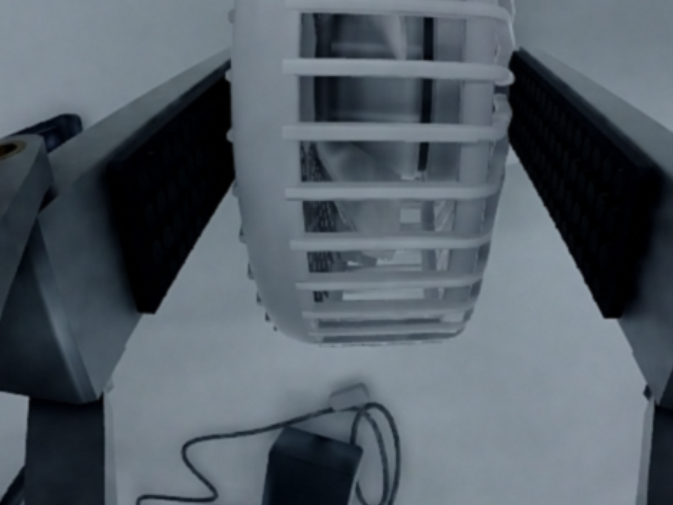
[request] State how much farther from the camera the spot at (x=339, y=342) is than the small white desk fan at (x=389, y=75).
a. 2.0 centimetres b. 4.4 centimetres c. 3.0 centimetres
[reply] b
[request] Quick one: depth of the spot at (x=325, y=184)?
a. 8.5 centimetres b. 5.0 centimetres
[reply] a
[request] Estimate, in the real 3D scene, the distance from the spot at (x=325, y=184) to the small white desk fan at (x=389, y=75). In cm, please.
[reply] 1.9 centimetres
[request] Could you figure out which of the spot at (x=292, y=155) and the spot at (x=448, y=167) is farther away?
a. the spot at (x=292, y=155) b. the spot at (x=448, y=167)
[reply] b
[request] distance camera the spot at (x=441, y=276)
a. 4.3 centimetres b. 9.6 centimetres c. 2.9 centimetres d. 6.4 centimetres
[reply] b
